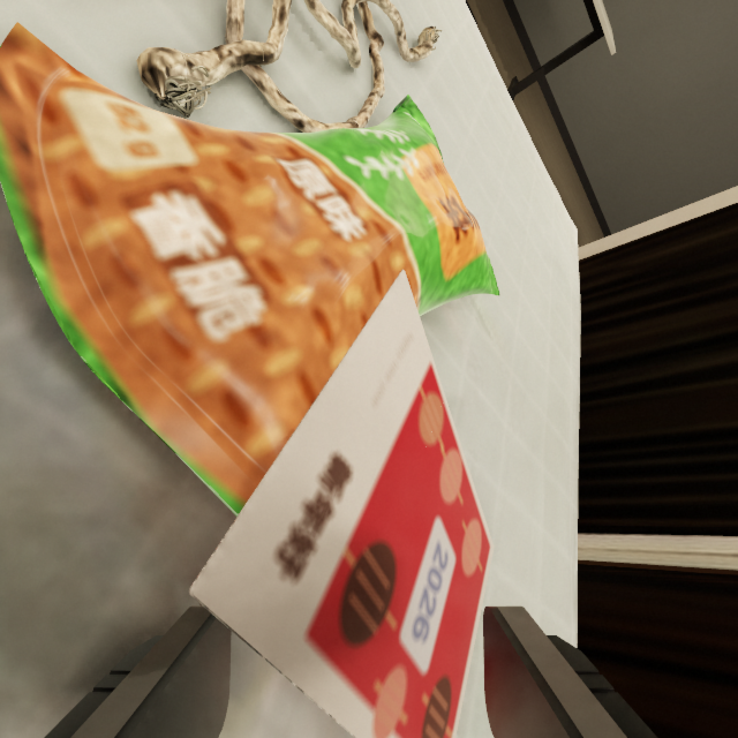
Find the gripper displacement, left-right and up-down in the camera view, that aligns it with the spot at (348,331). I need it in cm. left 0.2 centimetres, then up 6.5 centimetres
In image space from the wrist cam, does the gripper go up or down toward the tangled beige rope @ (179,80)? up
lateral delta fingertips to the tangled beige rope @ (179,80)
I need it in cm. left 5.2 centimetres
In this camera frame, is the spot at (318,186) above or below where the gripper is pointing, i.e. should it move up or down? up
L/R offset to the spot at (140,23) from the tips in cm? left 6.4 centimetres
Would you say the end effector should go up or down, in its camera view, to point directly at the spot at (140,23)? up
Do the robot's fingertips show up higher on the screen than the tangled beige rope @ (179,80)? no
